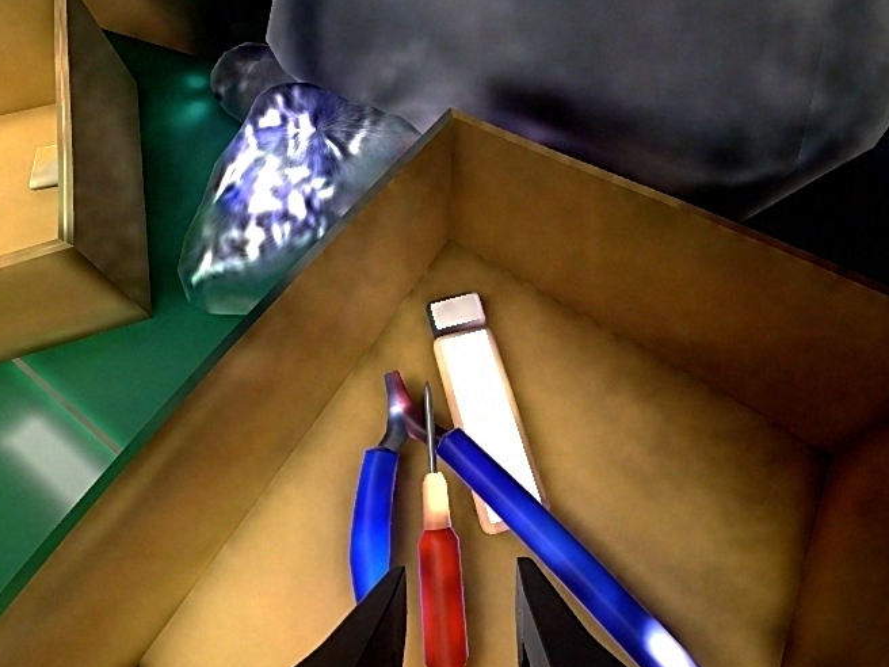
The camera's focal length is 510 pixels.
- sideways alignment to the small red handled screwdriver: 10 mm left
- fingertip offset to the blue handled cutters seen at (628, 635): 48 mm right; 46 mm down; 34 mm forward
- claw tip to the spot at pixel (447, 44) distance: 180 mm
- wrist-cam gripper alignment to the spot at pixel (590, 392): 49 mm right; 0 mm up
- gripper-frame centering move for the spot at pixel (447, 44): 8 mm left; 136 mm up
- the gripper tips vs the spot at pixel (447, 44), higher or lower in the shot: lower
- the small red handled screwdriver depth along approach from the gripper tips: 52 mm
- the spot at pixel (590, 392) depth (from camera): 208 mm
